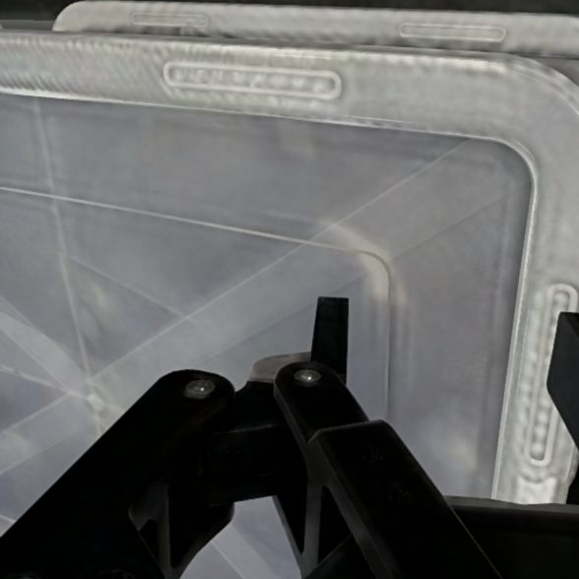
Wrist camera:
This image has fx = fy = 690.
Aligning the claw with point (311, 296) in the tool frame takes 4.1cm left and 5.4cm down.
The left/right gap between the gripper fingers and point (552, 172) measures 5.1cm right.
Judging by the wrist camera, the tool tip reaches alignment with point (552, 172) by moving up.
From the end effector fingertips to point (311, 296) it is 16.4cm.
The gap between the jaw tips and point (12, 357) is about 37.9cm.
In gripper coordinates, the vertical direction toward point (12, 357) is down.
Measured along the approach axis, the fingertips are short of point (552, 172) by 9.9cm.
